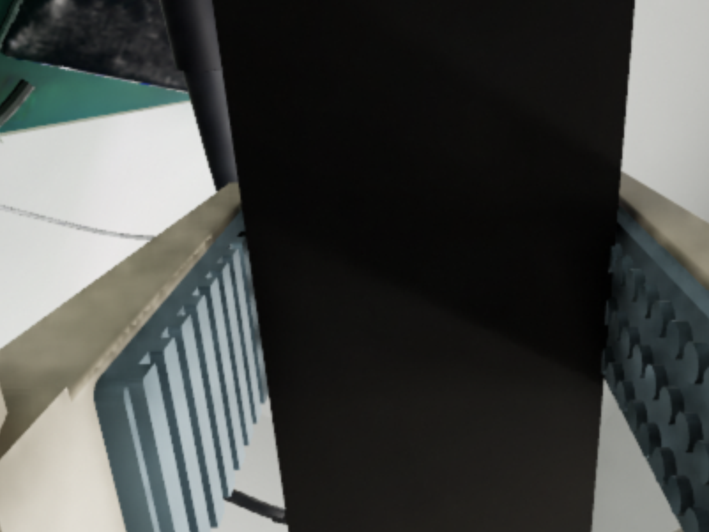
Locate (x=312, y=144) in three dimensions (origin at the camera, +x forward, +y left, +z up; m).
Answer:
(0.071, 0.004, 0.012)

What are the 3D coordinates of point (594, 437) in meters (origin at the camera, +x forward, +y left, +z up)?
(0.081, -0.028, -0.020)

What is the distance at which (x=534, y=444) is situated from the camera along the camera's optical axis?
0.08m

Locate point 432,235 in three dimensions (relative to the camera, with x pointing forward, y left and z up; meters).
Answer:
(0.074, -0.008, 0.003)

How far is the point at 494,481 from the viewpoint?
0.08 m

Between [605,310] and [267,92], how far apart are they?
0.04 meters

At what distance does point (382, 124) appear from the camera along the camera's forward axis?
2.76 inches

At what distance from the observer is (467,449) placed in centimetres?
8.3

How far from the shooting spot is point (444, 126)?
7.0cm

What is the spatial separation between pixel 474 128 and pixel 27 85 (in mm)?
316

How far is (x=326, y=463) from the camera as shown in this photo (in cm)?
8.5

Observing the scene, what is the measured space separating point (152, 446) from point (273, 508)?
0.29 metres

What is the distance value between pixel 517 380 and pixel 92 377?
0.156ft

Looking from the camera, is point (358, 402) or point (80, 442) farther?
point (358, 402)

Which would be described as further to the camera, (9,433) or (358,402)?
(358,402)

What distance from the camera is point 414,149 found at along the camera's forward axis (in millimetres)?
71

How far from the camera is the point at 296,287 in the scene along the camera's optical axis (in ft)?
0.25

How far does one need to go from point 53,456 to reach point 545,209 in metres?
0.05

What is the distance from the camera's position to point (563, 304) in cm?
7.5
